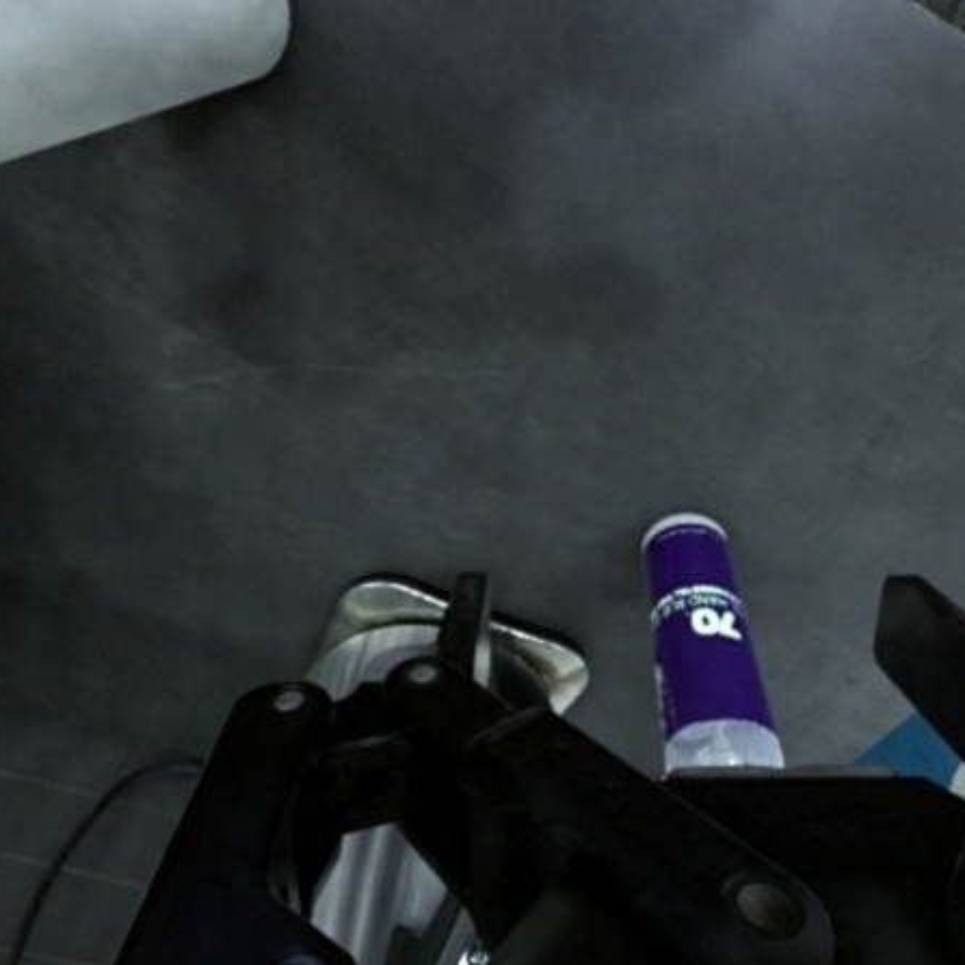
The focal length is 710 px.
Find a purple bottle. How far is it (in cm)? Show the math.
Location: (708, 673)
Edge pixels: (653, 649), (750, 638)
Size in pixels = sqrt((750 - 653)**2 + (649 - 638)**2) = 98 px
Physical size ~ 4.4 cm
Distance from the camera = focal length * physical size / size in pixels = 710 * 4.4 / 98 = 31.9 cm
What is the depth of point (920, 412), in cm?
34.7
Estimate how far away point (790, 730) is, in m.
0.50
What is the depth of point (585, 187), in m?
0.29
